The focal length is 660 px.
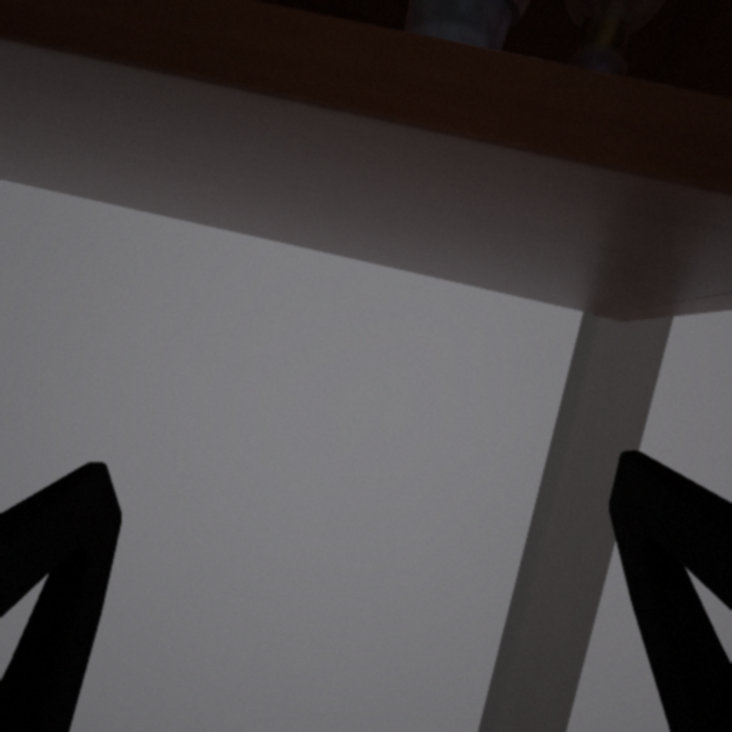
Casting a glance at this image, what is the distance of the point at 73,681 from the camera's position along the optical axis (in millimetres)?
102

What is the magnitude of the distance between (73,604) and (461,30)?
0.220 meters

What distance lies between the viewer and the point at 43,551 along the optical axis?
94 millimetres

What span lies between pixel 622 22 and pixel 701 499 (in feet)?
0.936

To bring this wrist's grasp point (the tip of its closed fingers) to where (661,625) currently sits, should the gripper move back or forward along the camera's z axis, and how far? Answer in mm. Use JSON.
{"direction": "back", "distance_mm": 18}

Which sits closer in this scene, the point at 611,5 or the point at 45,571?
the point at 45,571

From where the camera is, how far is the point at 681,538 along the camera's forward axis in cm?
9.3

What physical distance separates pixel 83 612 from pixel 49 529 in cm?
1.9

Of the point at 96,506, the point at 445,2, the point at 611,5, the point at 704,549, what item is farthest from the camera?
the point at 611,5

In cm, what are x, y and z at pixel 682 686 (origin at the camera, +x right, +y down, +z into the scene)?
(4.6, 4.6, 9.5)

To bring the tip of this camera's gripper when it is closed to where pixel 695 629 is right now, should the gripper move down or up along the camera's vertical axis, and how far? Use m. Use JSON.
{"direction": "down", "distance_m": 0.019}

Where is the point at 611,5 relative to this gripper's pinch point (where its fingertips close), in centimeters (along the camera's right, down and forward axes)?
(11.2, -18.5, 18.0)

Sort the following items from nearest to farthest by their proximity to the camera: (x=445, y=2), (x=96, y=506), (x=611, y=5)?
1. (x=96, y=506)
2. (x=445, y=2)
3. (x=611, y=5)

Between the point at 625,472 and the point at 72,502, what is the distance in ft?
0.297

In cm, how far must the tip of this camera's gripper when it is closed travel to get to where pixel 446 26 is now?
18.6

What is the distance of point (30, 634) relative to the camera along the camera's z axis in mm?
101

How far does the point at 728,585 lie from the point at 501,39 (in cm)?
22.1

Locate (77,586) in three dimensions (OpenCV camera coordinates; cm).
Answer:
(-4.6, 3.5, 10.5)

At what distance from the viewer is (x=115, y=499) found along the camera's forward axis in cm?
11.9

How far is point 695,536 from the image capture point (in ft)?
0.291

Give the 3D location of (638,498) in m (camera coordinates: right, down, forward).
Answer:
(0.044, 0.021, 0.107)

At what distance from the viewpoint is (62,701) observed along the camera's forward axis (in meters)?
0.099

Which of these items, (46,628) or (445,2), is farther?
(445,2)

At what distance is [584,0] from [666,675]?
30.2 cm

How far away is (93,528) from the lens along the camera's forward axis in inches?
4.31

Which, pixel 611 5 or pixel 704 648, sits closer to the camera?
pixel 704 648

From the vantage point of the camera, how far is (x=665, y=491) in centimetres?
9.7
